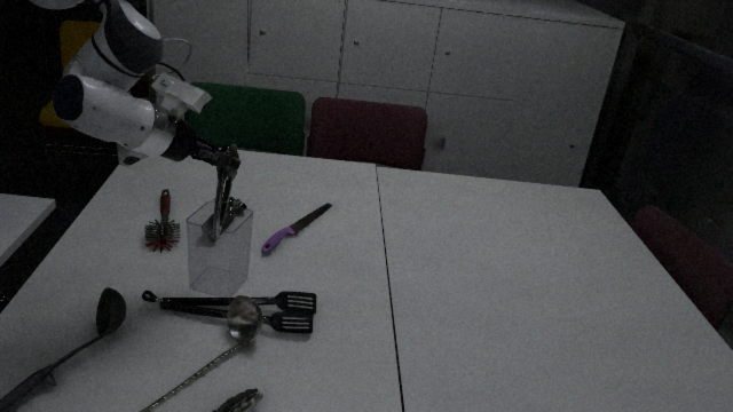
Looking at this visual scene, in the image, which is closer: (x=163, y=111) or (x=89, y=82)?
(x=89, y=82)

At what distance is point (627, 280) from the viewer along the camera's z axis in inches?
60.79

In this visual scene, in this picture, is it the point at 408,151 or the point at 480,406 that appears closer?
the point at 480,406

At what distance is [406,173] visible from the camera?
1.95m

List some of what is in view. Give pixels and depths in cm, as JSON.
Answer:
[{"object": "black plastic ladle", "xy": [116, 310], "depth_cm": 109.2}, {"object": "metal ladle", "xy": [251, 326], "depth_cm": 118.2}, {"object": "clear utensil holder", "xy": [219, 272], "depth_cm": 124.4}]

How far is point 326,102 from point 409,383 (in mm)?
1508

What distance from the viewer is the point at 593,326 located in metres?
1.35

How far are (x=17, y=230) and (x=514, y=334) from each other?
111.6cm

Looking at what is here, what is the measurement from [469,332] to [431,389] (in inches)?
7.93

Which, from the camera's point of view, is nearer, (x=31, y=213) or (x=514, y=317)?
(x=514, y=317)

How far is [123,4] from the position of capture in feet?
3.26

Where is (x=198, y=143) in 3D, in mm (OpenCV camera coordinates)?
(-300, -111, 1095)

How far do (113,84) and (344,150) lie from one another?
1555 mm

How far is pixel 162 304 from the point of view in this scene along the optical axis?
1.21m

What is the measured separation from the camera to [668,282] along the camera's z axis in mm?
1565

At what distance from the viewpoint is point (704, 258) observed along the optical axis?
170.3 centimetres

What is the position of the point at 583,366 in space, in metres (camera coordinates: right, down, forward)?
(0.435, 0.322, 1.227)

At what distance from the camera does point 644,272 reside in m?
1.59
